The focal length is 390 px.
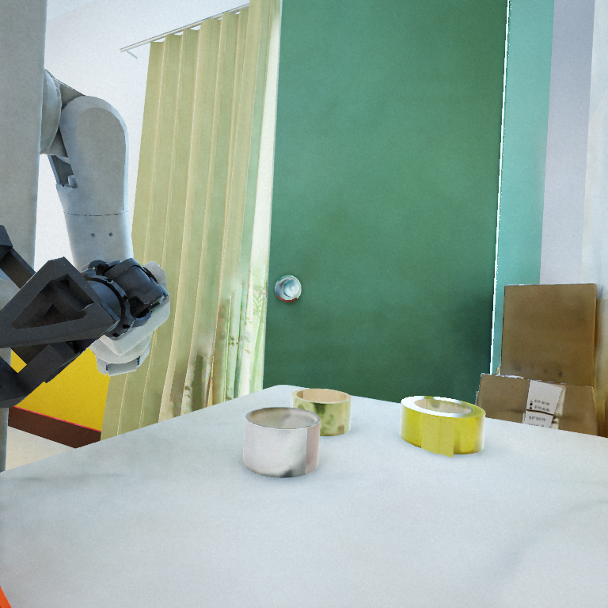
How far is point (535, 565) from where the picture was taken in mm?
278

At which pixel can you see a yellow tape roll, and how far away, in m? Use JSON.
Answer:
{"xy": [435, 435], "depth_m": 0.483}

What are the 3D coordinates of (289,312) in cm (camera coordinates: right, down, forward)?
(-4.5, 2.6, 119.2)

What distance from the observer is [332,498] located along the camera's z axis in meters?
0.360

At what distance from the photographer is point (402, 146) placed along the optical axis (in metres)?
1.266

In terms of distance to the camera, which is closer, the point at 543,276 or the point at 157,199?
the point at 543,276

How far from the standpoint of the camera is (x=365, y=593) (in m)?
0.243

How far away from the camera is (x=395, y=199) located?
4.144 ft

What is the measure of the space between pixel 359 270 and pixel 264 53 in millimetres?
1125

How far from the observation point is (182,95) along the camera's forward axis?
1890mm

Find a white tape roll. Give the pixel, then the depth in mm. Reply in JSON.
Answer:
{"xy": [294, 452], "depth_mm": 397}

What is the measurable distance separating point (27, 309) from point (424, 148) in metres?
1.266

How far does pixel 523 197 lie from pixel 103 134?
1.268 metres

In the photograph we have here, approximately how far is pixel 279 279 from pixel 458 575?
970 millimetres

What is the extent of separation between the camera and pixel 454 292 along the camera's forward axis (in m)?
1.314

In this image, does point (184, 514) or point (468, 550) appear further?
point (184, 514)

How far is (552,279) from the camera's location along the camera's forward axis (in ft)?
4.162

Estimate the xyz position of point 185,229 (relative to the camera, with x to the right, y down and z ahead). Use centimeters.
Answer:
(-55.5, -35.1, 180.6)
